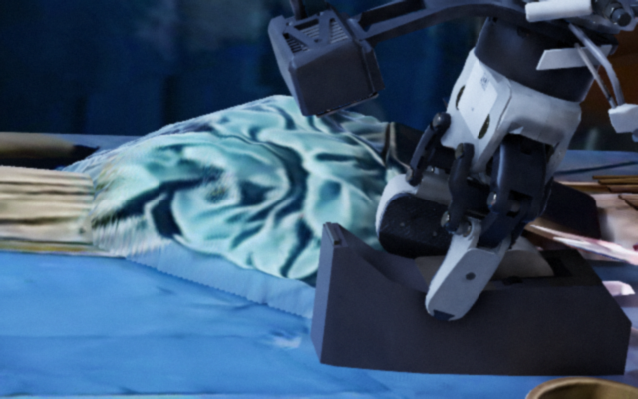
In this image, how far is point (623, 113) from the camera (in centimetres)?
62.2

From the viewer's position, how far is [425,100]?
4.954 feet

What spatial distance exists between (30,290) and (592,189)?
45.2 cm

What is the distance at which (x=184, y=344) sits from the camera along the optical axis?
0.79 m

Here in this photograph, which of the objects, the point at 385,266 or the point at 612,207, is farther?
the point at 612,207

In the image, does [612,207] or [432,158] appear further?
[612,207]

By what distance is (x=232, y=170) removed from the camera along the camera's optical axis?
35.12 inches

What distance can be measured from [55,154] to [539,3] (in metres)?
0.49

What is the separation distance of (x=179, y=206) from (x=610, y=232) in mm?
300

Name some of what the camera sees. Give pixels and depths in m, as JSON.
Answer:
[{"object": "black tape dispenser", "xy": [568, 298], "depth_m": 0.705}]

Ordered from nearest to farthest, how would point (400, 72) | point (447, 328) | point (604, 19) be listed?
point (604, 19) < point (447, 328) < point (400, 72)

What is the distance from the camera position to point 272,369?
0.78 meters

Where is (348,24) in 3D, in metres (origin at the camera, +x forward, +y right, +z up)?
(0.646, 0.013, 0.079)

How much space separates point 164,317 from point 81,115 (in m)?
0.65

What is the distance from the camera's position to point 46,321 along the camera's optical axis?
79.6cm

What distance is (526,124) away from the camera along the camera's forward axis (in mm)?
644

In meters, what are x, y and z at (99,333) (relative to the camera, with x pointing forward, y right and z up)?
(0.791, -0.121, -0.074)

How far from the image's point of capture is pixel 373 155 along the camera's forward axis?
36.33 inches
